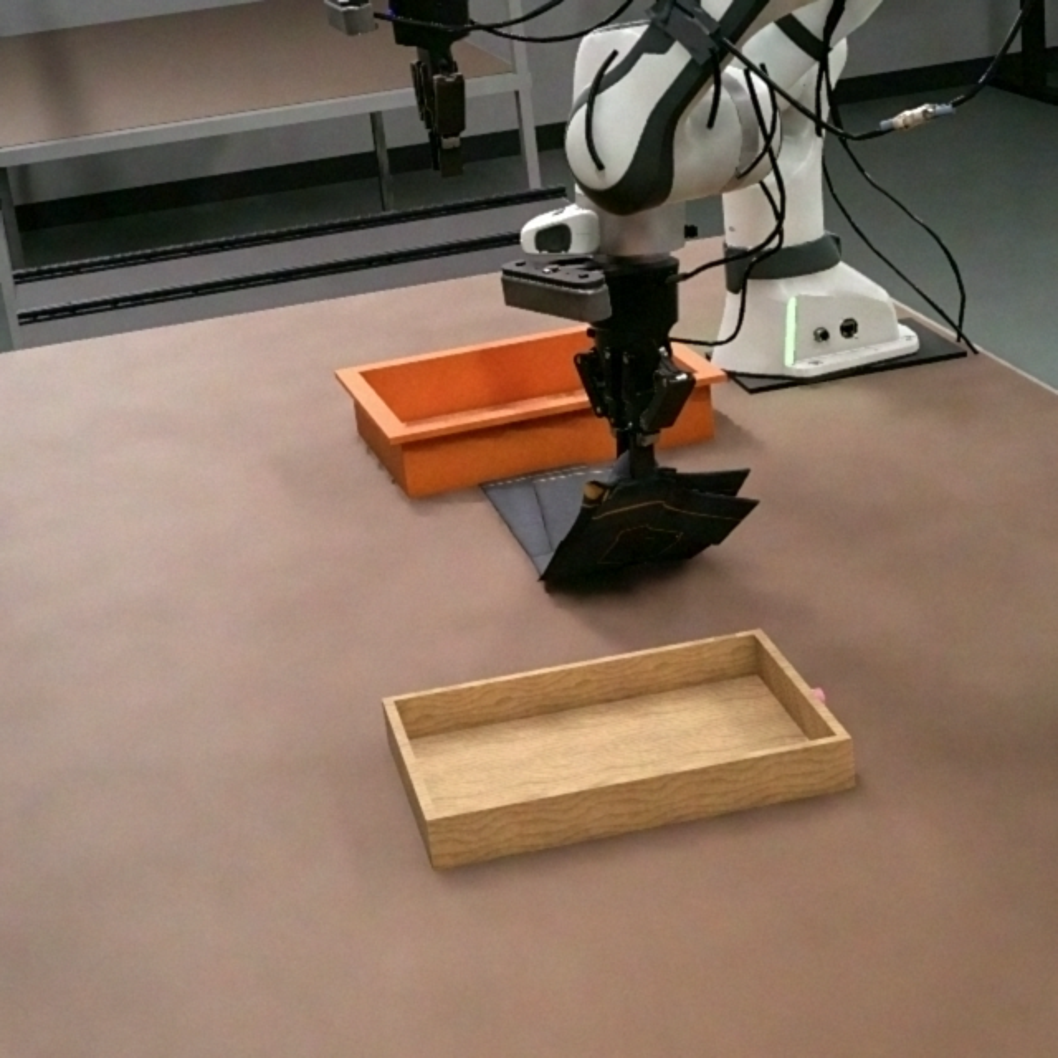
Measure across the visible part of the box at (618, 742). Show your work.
Physical span: about 31.1 cm
Edges: (403, 785), (824, 703)
Span in the image = sqrt((824 - 403)^2 + (785 - 703)^2) = 429 px
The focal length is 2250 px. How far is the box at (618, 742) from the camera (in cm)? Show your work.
Depth = focal length * physical span / span in the image = 2250 * 31.1 / 429 = 163.1 cm
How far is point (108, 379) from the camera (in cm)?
286.7
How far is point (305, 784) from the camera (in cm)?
169.6
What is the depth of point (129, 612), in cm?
207.8
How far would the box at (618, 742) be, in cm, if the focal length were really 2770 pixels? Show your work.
Depth = focal length * physical span / span in the image = 2770 * 31.1 / 429 = 200.8 cm
